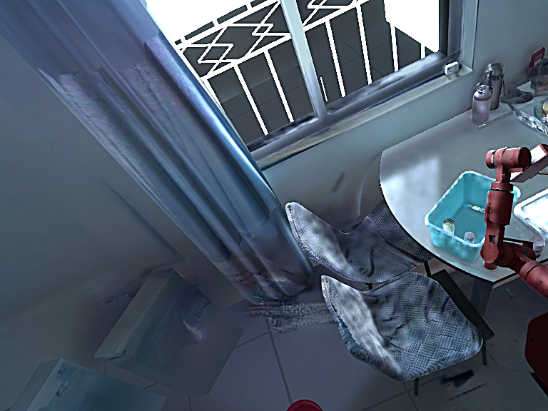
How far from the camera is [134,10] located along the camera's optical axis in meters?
1.011

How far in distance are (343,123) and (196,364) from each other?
1527 millimetres

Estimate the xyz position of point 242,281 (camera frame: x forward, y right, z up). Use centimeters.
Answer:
(201.5, -17.9, -42.7)

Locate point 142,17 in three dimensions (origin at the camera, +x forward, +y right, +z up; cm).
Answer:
(103.0, -37.8, 54.0)

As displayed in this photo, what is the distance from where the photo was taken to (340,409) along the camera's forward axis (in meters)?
1.885

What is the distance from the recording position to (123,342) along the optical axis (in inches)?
61.11

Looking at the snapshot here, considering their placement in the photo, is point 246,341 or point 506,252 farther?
point 246,341

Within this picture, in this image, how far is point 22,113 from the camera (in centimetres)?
124.1

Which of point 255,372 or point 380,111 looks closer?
point 380,111

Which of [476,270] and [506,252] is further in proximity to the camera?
[476,270]

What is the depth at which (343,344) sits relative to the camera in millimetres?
2077

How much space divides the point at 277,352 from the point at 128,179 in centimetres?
135.2

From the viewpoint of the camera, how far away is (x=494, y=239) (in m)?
1.054

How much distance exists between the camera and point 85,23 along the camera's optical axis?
3.096 feet

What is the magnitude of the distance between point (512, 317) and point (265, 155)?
1544 millimetres

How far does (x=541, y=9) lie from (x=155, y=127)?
1711 mm

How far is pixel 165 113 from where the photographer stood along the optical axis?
46.46 inches

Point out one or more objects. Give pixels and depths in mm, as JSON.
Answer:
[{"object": "chair", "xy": [401, 335], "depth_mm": 1571}, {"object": "pink thermos bottle", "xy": [481, 100], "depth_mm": 1673}, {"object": "steel thermos bottle", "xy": [494, 85], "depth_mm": 1689}]
